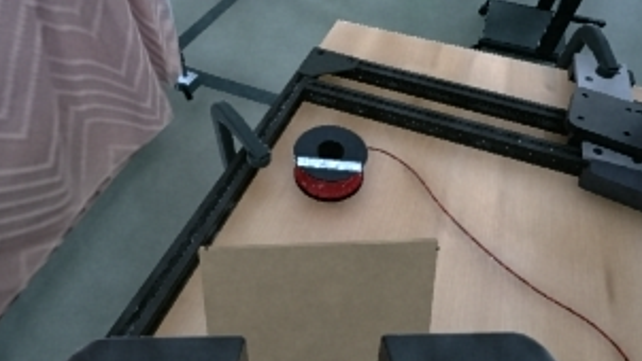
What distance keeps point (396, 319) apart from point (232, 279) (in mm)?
78

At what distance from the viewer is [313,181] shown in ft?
1.109

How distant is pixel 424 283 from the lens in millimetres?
181

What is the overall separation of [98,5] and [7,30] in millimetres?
285

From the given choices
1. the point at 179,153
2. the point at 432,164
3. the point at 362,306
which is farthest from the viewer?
the point at 179,153

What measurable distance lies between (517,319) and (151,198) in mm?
1354

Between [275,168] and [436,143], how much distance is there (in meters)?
0.167

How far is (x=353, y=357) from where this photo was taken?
193 mm

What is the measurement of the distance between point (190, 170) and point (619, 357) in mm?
1421

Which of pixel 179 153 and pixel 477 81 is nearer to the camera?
pixel 477 81

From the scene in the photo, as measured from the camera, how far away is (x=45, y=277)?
1.224m

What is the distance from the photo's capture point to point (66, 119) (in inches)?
41.13

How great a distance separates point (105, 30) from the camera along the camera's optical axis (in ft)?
3.574

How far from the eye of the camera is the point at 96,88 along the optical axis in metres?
1.118

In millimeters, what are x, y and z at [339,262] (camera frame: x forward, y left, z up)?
(175, -8, -35)

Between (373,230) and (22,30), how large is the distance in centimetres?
96.7

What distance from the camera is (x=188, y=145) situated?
5.175ft

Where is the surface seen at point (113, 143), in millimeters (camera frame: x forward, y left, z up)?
(1254, 673, 126)

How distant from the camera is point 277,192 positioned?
0.351m

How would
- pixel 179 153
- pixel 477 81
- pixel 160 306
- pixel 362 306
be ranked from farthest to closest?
pixel 179 153 → pixel 477 81 → pixel 160 306 → pixel 362 306

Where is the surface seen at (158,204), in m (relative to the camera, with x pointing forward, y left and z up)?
(1.398, 0.581, -0.081)
